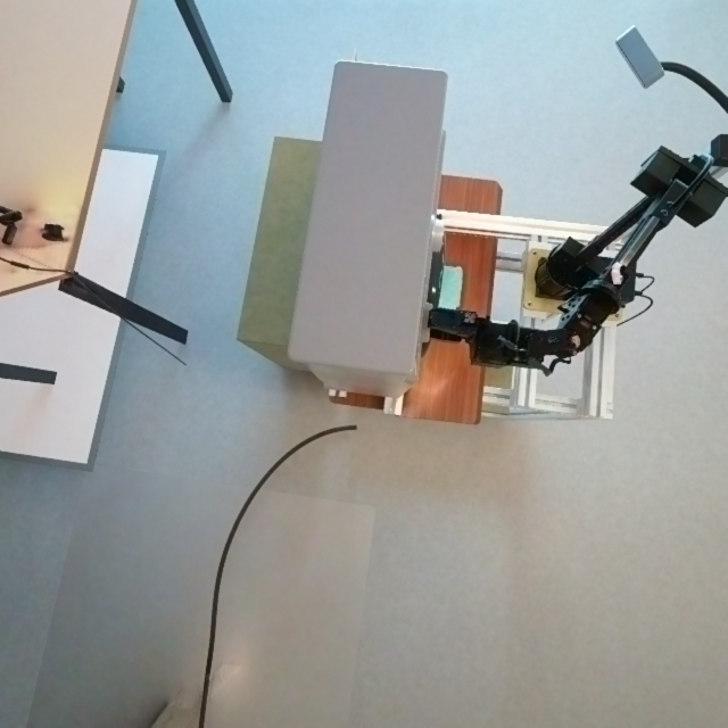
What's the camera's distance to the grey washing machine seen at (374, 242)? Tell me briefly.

The grey washing machine seen at (374, 242) sits about 45.7 cm away.

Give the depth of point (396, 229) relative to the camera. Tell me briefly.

Estimated at 45.9 cm.

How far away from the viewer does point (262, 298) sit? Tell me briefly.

The camera is 111.4 cm from point (262, 298).

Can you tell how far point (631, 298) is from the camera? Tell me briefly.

Approximately 82.5 cm.

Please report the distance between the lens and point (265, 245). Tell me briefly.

Around 113.7 cm.

